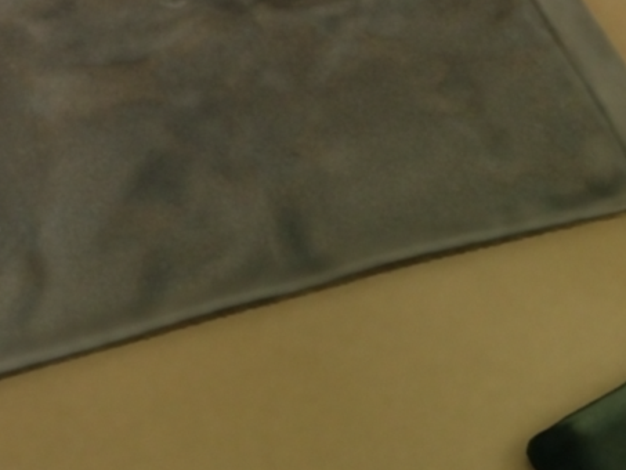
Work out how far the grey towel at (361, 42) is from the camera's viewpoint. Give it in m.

Approx. 0.493 m.

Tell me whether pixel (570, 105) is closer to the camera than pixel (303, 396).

No.

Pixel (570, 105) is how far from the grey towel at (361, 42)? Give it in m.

Approx. 0.084 m.

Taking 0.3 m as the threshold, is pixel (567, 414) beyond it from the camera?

Yes.

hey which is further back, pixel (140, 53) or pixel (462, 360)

Pixel (140, 53).

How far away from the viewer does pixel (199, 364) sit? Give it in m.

Approx. 0.413 m.

